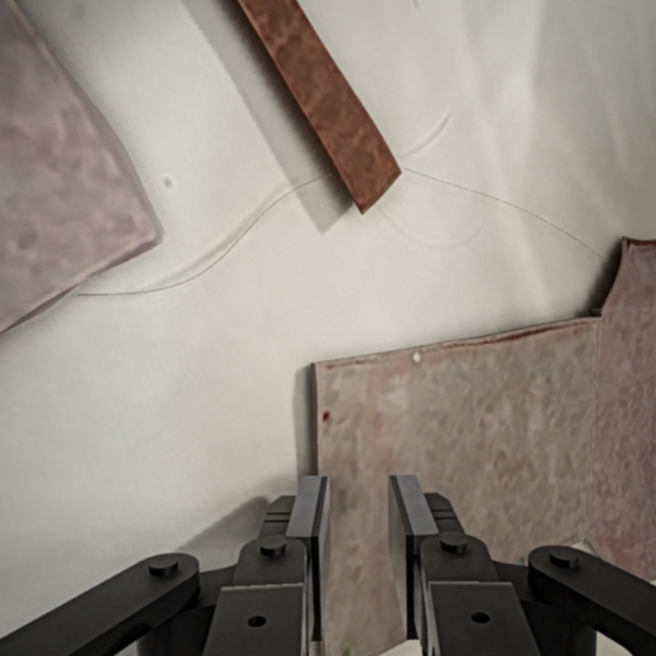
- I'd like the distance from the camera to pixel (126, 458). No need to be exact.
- roughly 14 centimeters
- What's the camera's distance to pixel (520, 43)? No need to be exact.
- roughly 20 centimeters
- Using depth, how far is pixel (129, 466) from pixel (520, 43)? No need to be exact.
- roughly 17 centimeters
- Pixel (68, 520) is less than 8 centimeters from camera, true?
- no
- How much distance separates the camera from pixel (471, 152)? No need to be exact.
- roughly 19 centimeters
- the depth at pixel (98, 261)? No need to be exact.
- roughly 13 centimeters
